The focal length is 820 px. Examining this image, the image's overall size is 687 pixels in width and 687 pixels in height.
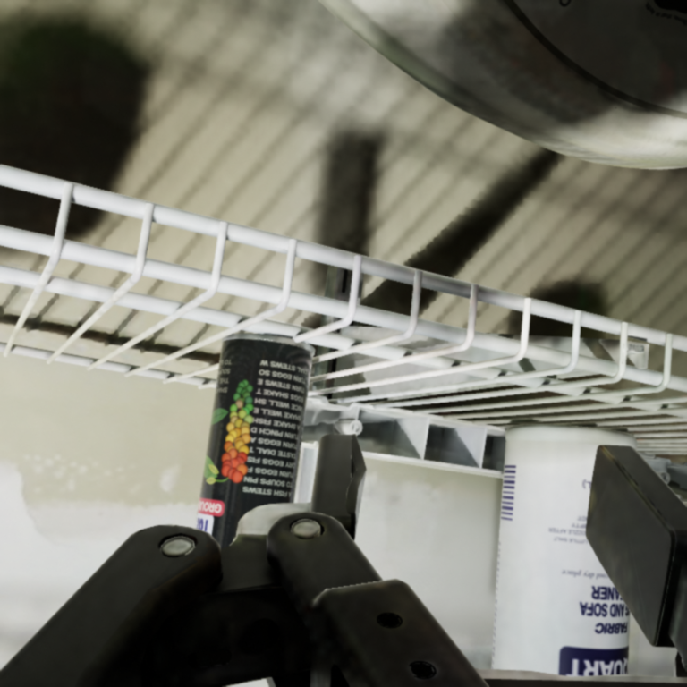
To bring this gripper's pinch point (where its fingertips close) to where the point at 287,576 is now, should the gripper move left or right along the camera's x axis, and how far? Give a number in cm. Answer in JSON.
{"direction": "left", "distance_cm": 3.4}

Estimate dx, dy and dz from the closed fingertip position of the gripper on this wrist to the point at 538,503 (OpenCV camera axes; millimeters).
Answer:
(89, 67, 317)

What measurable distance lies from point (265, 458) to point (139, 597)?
224mm

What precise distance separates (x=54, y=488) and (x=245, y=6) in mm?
397

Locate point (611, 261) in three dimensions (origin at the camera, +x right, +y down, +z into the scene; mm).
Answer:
(255, -78, 779)

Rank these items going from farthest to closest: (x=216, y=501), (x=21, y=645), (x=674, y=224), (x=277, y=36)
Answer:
(x=674, y=224)
(x=277, y=36)
(x=21, y=645)
(x=216, y=501)

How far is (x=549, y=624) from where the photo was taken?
0.47m

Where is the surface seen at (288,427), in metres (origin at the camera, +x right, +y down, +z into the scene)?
(-0.022, 0.034, 0.333)

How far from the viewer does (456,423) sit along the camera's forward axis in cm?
57.5

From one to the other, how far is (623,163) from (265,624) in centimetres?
44.6

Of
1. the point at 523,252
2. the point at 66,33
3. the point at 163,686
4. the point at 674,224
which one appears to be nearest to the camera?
the point at 163,686

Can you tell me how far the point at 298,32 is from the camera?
0.67 metres

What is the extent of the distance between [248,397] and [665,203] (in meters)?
0.63

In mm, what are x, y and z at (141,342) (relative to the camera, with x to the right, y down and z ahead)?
(-144, -1, 586)

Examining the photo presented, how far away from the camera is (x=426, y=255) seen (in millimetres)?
695

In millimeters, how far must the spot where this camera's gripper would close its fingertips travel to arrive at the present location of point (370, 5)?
306

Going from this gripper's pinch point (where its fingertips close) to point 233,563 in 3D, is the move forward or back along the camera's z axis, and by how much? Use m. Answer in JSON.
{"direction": "back", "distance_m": 0.050}

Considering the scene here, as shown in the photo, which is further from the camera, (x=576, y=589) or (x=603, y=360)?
(x=576, y=589)

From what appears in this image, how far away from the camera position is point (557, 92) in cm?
41.9

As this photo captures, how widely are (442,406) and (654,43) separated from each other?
34.1cm

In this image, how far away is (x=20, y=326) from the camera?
38.2 cm

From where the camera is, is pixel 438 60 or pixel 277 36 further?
pixel 277 36

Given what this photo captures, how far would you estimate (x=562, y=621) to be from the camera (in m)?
0.47

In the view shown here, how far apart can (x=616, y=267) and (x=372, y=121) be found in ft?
0.91

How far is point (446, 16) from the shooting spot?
15.15 inches

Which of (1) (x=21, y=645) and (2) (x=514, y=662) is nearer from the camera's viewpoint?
(2) (x=514, y=662)

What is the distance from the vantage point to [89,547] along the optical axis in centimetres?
55.5
